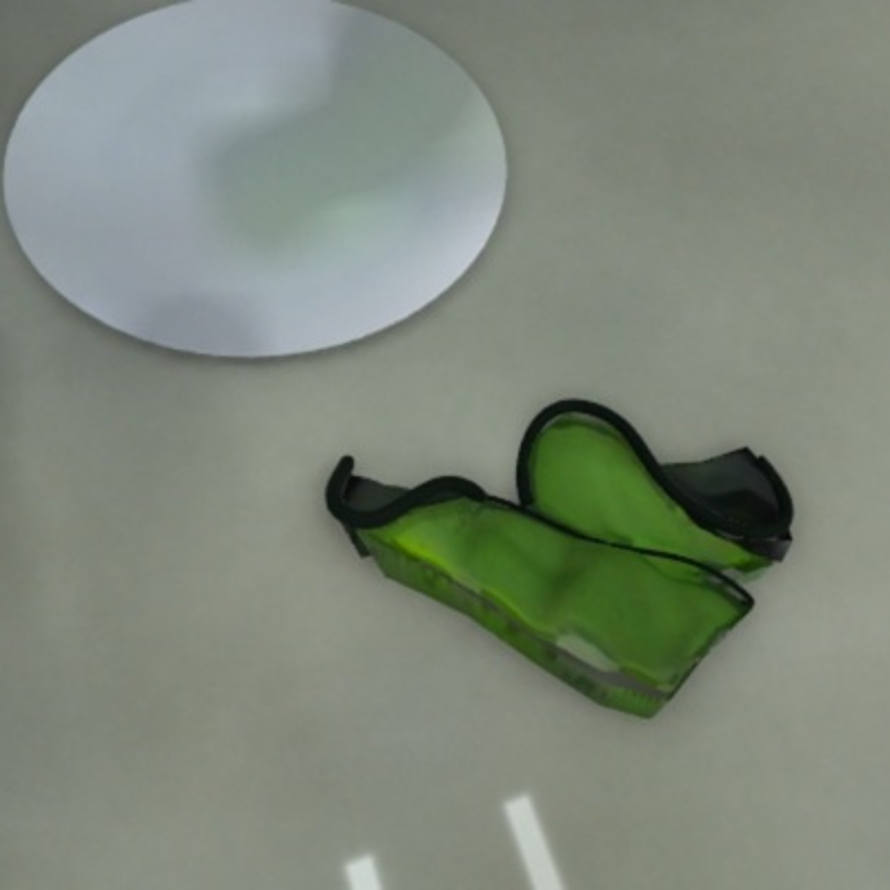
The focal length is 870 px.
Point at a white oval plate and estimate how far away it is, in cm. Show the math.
Pixel: (283, 134)
Edge pixels: (4, 178), (505, 178)
Size in the image = 505 − 4 = 501 px
Actual size ≈ 27.3 cm
Distance = focal length × actual size / size in the image = 870 × 27.3 / 501 = 47.4 cm
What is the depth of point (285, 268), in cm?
46.2
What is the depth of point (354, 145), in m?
0.508
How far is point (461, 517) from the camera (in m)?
0.395
